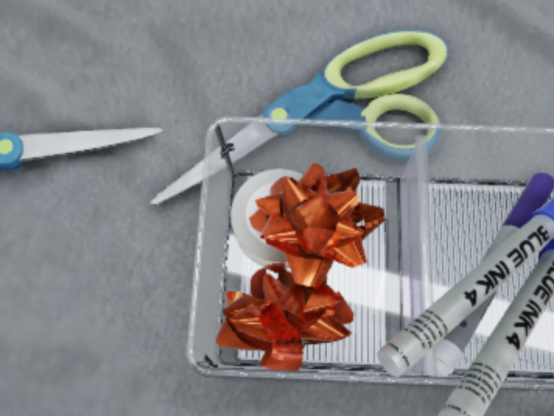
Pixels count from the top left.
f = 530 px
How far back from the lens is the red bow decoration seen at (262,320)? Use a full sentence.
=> From the lens, the red bow decoration seen at (262,320) is about 0.247 metres away.
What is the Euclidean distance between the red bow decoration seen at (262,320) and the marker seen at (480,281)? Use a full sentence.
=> A string stretched from the red bow decoration seen at (262,320) to the marker seen at (480,281) would measure 0.103 metres.
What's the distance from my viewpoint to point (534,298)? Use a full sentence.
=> In this image, the depth of point (534,298) is roughly 0.244 metres.
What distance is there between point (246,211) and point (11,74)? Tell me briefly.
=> The estimated distance from point (11,74) to point (246,211) is 0.188 metres.
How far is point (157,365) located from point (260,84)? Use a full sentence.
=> The segment joining point (157,365) and point (260,84) has a length of 0.182 metres.
